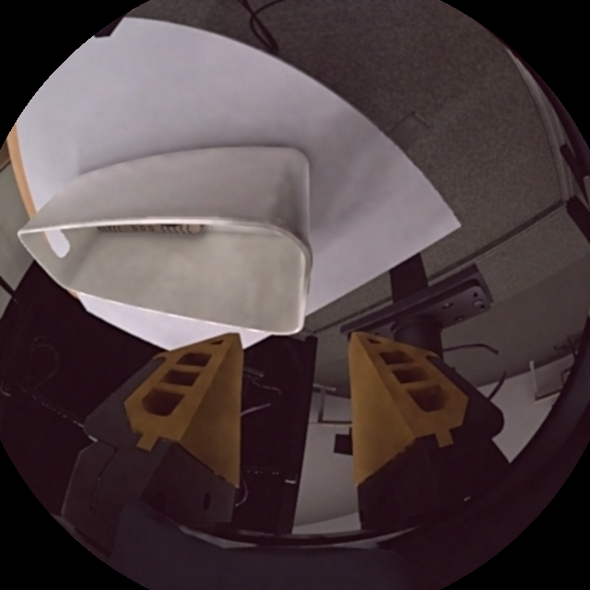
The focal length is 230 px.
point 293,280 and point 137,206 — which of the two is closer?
point 137,206

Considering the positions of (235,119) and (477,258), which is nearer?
(235,119)

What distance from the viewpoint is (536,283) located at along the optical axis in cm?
91.6

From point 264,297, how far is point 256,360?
1636 mm

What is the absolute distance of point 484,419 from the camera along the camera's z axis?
33 millimetres

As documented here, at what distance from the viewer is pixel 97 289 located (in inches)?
6.42

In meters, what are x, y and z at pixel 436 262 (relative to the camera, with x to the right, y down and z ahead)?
(0.731, -0.169, 1.006)

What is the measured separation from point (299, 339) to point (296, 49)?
1.957 m

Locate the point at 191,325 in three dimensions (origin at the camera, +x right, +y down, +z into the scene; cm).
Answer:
(-21.5, 6.4, 43.3)

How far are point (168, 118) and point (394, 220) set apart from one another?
0.193m

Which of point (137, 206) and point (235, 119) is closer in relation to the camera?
point (137, 206)

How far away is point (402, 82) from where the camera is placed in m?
0.401

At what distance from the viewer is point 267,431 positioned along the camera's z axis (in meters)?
1.446

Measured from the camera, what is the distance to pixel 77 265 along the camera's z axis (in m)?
0.176

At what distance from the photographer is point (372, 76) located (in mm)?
412

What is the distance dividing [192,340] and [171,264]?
40.1cm

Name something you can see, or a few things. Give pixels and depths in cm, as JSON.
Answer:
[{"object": "long white plastic bin", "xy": [176, 271], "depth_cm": 17.4}]

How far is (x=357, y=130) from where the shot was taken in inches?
4.41
